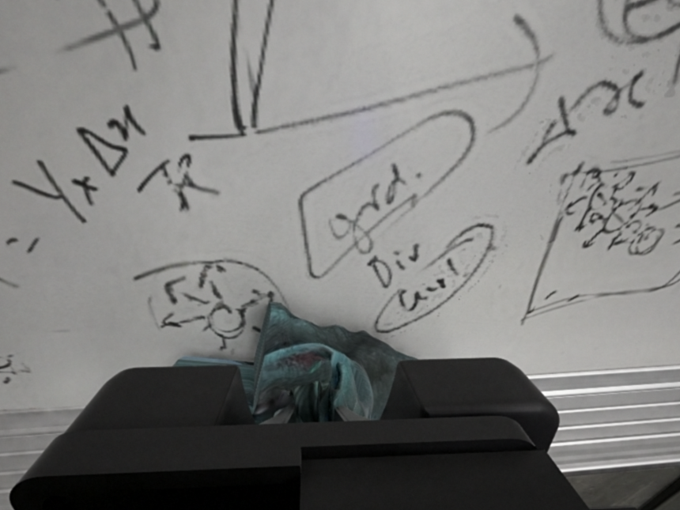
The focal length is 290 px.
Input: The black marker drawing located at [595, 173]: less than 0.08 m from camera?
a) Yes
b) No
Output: b
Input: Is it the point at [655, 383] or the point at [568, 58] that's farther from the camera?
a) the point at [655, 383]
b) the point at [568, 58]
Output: a
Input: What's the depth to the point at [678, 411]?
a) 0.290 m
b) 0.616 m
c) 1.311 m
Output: a
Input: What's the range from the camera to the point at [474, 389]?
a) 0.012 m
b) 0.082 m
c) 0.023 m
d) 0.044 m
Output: d
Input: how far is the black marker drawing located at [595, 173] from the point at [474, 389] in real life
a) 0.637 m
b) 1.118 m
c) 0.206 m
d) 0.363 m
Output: c
